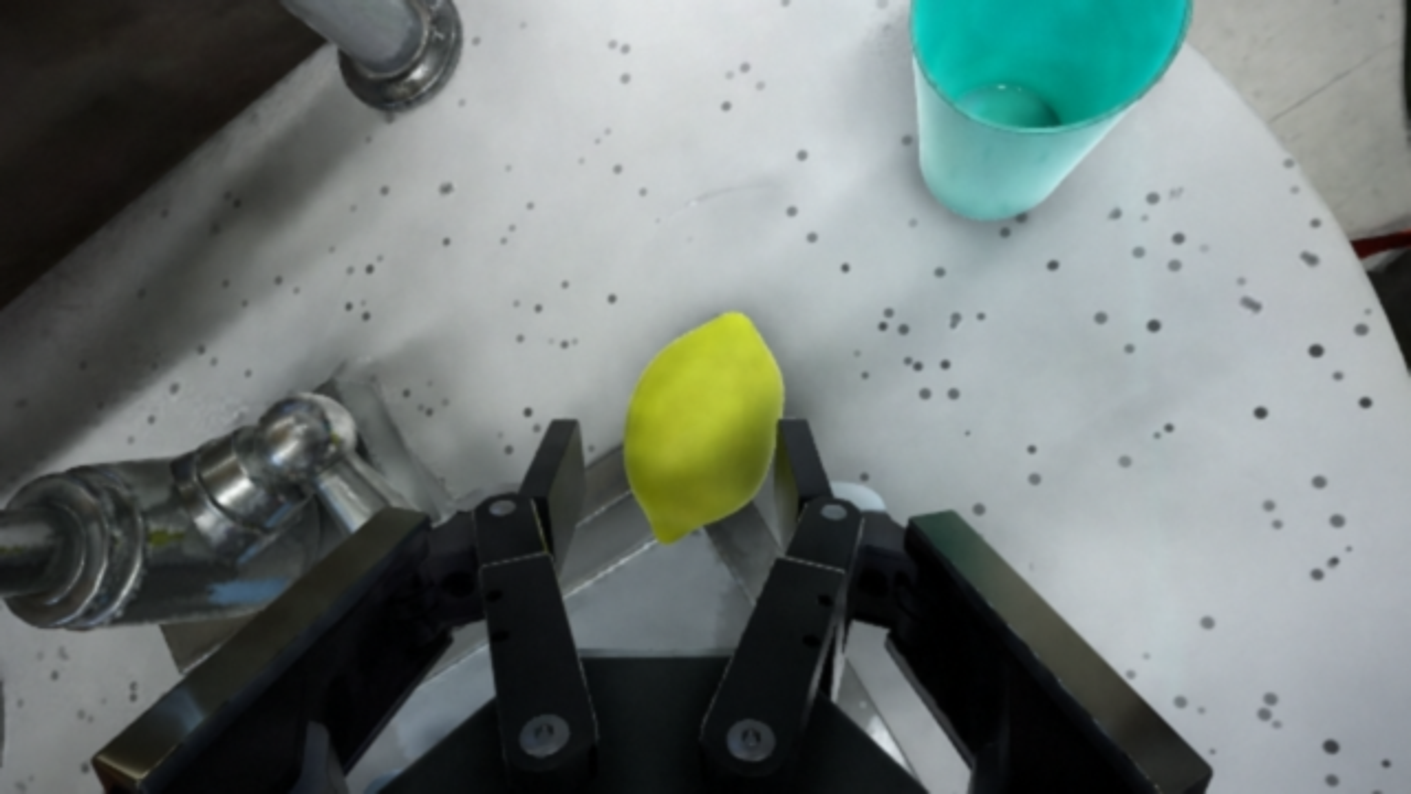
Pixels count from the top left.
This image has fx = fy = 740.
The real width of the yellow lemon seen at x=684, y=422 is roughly 4.4 cm.
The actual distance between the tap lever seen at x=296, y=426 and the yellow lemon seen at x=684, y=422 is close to 9.5 cm.
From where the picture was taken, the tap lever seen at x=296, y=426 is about 17.9 cm away.
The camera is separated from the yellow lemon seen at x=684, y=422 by 17.4 cm.
